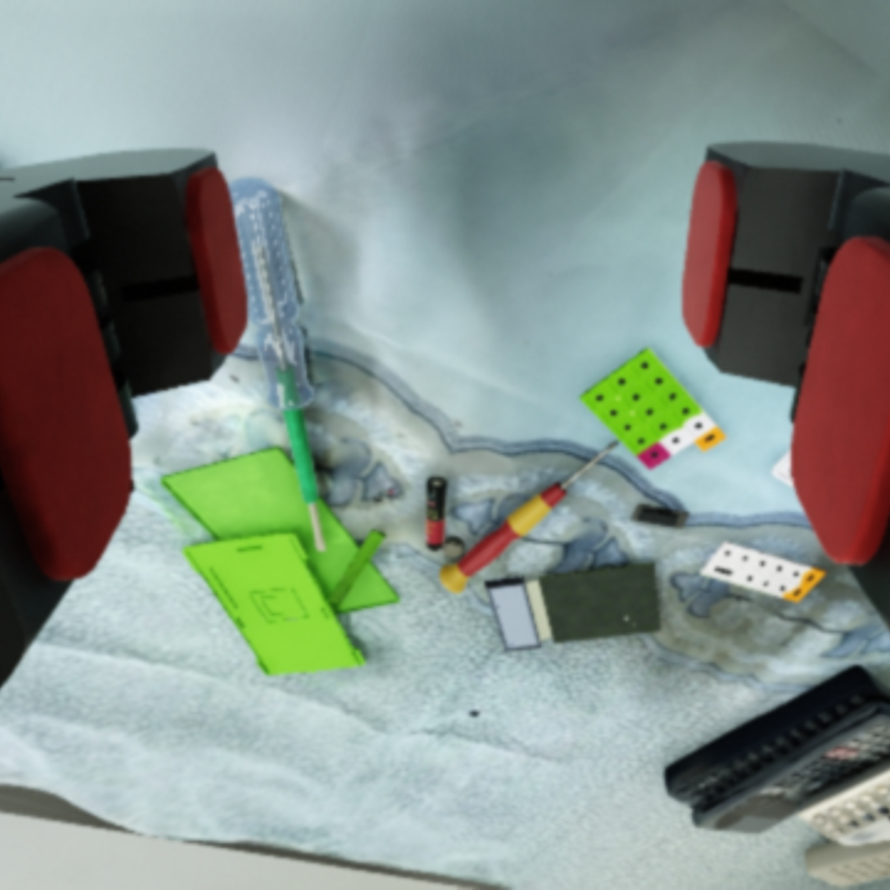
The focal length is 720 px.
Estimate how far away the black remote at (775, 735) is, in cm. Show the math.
Physical size: about 15.9 cm
Opposite edges: (667, 788), (884, 683)
Size in the image = sqrt((884 - 667)^2 + (788 - 683)^2) = 241 px
Depth = focal length * physical size / size in the image = 720 * 15.9 / 241 = 47.5 cm
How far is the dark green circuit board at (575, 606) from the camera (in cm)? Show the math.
Physical size: about 9.3 cm
Opposite edges: (494, 616), (657, 598)
Size in the image = sqrt((657 - 494)^2 + (616 - 598)^2) = 164 px
Depth = focal length * physical size / size in the image = 720 * 9.3 / 164 = 40.8 cm
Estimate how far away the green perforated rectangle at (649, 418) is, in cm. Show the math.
Physical size: about 3.8 cm
Opposite edges: (623, 442), (684, 389)
Size in the image = sqrt((684 - 623)^2 + (442 - 389)^2) = 81 px
Depth = focal length * physical size / size in the image = 720 * 3.8 / 81 = 33.8 cm
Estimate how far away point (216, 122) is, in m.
0.259
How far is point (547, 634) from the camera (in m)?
0.424
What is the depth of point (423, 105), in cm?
25.7
